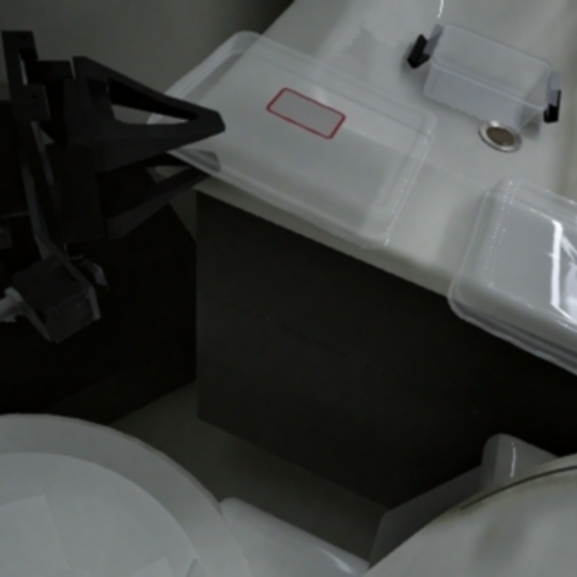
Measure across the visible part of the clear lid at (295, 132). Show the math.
Real span ≈ 15.5 cm
Edge pixels: (180, 78), (413, 187)
Apparent span = √((413 − 180)² + (187 − 78)²) = 257 px
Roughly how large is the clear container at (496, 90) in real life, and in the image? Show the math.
Real span ≈ 20.4 cm
Edge pixels: (412, 49), (559, 107)
Apparent span = √((559 − 412)² + (107 − 49)²) = 158 px
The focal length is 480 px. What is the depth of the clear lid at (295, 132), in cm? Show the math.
Depth = focal length × real span / apparent span = 480 × 15.5 / 257 = 28.9 cm
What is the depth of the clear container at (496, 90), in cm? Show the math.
Depth = focal length × real span / apparent span = 480 × 20.4 / 158 = 62.0 cm
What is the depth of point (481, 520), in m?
0.302
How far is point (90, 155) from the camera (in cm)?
22.0
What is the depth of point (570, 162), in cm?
58.5
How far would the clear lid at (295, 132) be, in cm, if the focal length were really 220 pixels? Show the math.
Depth = focal length × real span / apparent span = 220 × 15.5 / 257 = 13.3 cm
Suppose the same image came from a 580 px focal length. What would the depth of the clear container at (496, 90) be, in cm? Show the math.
Depth = focal length × real span / apparent span = 580 × 20.4 / 158 = 74.9 cm
